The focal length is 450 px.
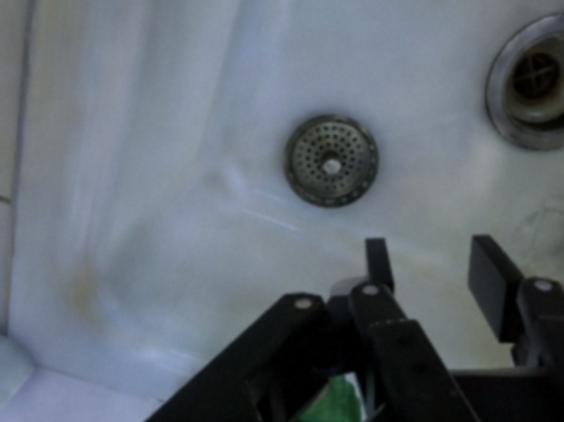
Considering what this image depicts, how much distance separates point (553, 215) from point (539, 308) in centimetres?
36.8

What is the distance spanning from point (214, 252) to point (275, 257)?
53 mm

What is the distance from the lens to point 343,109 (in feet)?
1.300

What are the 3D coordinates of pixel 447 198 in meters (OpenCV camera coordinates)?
(0.162, -0.012, 0.417)

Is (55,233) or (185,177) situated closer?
(55,233)

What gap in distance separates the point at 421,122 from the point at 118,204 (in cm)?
26.2

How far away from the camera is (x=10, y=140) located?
0.759 feet

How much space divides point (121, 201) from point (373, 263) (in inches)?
6.78

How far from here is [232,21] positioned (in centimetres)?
33.9

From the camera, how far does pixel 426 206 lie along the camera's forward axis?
1.389ft

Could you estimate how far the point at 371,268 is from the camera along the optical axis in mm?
137

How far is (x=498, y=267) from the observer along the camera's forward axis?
0.130 m

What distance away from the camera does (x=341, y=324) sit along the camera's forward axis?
4.68 inches

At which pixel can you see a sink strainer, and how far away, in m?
(335, 156), 0.400 m

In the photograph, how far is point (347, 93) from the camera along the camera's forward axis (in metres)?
0.389

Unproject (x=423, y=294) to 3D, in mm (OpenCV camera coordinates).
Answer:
(140, 82, 421)

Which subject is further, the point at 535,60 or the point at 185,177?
the point at 535,60

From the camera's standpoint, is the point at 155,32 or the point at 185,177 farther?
the point at 185,177
